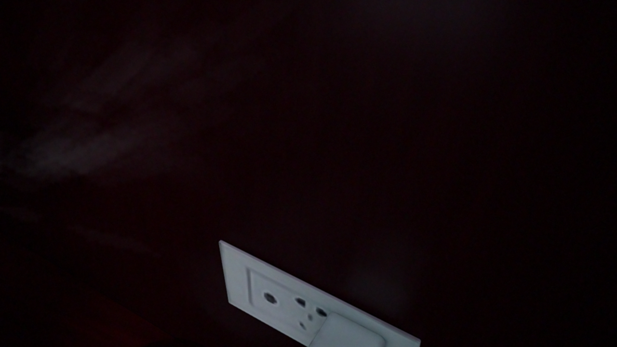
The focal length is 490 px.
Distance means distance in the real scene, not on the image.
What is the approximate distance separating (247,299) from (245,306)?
0.48 inches

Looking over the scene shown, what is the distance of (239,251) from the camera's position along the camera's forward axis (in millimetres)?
358

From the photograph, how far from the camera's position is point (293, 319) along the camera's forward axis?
37.1 cm

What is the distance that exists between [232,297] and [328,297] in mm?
103

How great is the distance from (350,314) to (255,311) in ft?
0.318

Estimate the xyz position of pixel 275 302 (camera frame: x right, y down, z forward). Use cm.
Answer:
(-2.5, 9.9, 37.1)

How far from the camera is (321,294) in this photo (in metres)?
0.335

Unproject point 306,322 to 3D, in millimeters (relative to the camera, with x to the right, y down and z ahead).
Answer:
(-1, 112, 364)

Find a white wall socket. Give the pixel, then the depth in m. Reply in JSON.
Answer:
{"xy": [250, 295], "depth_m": 0.384}

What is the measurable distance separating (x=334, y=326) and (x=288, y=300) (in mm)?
47

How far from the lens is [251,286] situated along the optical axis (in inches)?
14.81

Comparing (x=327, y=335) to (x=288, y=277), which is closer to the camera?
(x=327, y=335)

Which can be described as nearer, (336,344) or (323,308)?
(336,344)

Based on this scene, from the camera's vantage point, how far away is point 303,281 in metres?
0.341

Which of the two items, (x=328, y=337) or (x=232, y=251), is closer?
(x=328, y=337)

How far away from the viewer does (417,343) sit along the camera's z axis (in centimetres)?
31.1

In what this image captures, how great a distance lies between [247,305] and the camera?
396 mm

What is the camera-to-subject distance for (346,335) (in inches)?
12.74
